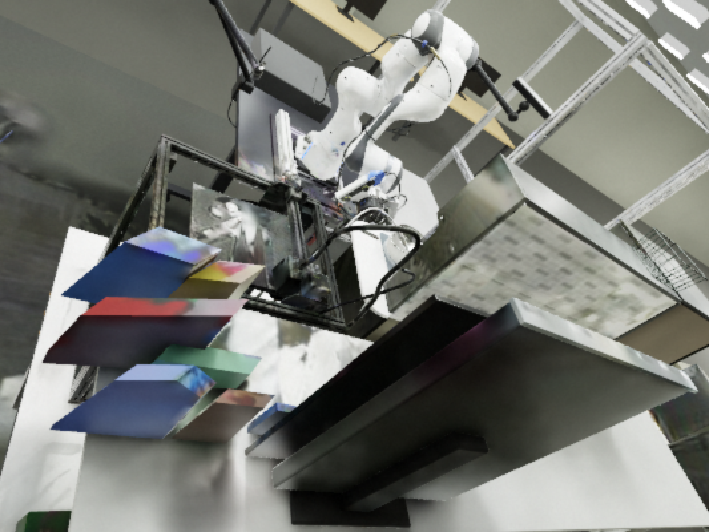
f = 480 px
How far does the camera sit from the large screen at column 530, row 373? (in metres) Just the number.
0.498
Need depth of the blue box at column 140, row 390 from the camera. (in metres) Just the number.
0.510
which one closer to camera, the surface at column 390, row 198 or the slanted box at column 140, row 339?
slanted box at column 140, row 339
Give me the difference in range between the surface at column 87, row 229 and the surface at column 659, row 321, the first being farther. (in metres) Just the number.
1.121
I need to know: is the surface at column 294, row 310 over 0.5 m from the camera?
Yes.
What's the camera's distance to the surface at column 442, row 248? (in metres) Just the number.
0.961
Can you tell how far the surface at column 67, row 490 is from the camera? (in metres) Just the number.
0.915
